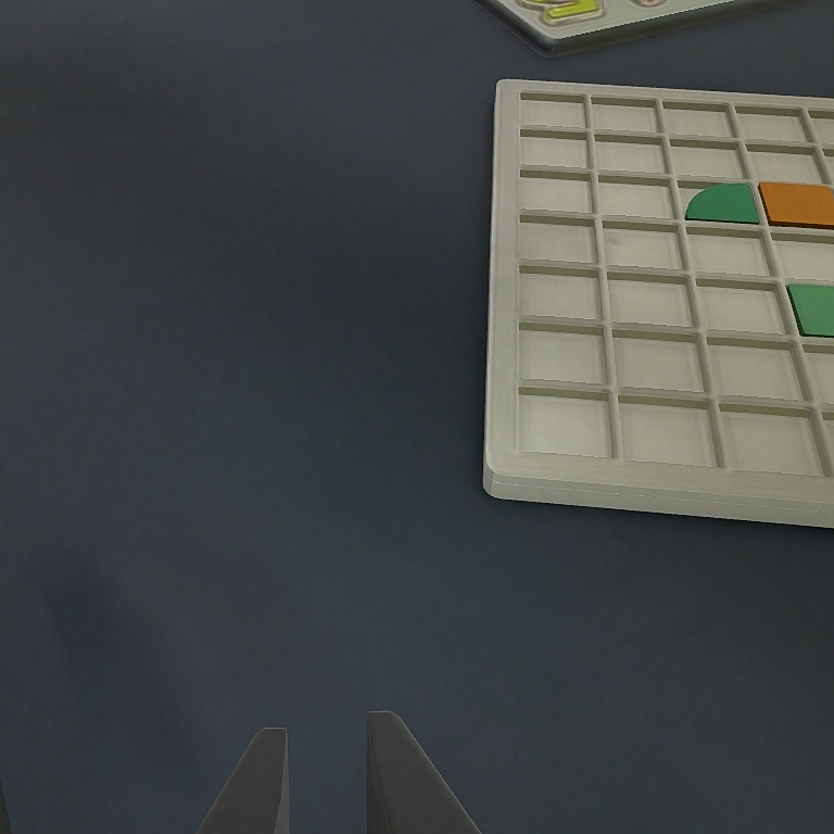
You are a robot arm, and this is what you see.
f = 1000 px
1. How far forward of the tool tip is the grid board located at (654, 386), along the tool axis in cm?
Looks like 18.8 cm.
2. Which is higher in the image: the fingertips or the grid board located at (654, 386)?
The grid board located at (654, 386) is higher in the image.
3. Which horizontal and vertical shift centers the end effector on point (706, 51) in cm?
The move is 17.9 cm right and 4.2 cm up.
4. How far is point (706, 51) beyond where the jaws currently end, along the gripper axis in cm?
Around 40.0 cm forward.
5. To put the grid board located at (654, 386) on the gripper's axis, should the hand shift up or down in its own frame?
To aim directly at the grid board located at (654, 386), the end effector must shift, in its own frame, down.
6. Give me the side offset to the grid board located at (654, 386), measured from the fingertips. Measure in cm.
Just about 10.0 cm right.
